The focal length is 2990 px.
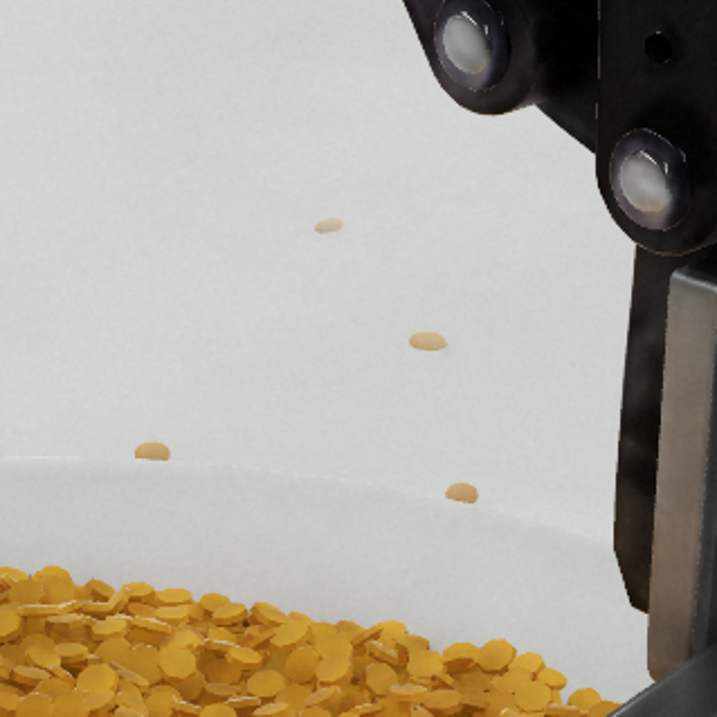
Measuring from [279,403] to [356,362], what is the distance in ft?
0.057

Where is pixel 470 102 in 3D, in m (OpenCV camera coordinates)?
(0.009, -0.020, 0.228)

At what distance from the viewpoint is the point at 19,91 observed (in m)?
0.515

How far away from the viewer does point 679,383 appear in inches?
8.73

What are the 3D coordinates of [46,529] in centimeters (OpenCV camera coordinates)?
(-3.4, 1.9, 32.6)

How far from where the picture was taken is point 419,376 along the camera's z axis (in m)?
0.406

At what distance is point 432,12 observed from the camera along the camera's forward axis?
228mm

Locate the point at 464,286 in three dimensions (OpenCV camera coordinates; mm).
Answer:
(15, -11, 437)

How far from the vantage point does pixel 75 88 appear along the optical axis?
51.7 cm

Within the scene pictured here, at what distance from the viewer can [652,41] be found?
21.4 cm

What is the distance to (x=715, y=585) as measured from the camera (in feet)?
0.739

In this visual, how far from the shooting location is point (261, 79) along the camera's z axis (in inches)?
20.65

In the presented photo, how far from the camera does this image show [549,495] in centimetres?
37.3
